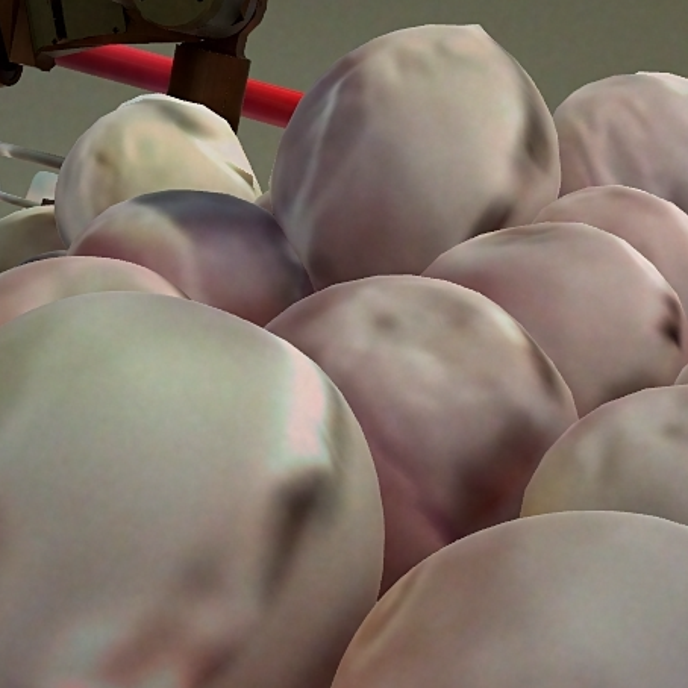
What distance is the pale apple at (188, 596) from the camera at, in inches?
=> 9.3 in
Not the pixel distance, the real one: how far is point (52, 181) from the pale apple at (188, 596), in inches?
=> 38.3 in
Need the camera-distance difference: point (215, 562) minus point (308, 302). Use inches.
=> -4.2 in
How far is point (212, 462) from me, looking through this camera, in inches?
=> 9.5 in
